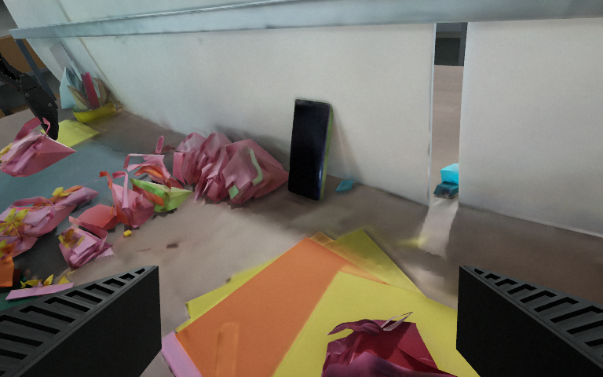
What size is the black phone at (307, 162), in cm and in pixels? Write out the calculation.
Real size ≈ 15.7 cm
Edges: (303, 196), (315, 101)
Apparent size = √((315 − 303)² + (196 − 101)²) = 96 px
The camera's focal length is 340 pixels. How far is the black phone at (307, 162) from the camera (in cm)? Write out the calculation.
Depth = focal length × real size ÷ apparent size = 340 × 15.7 ÷ 96 = 55.6 cm
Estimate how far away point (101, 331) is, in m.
0.08
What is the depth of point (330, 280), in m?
0.42
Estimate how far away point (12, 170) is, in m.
0.42
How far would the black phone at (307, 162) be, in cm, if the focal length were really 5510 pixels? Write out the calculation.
Depth = focal length × real size ÷ apparent size = 5510 × 15.7 ÷ 96 = 901.1 cm
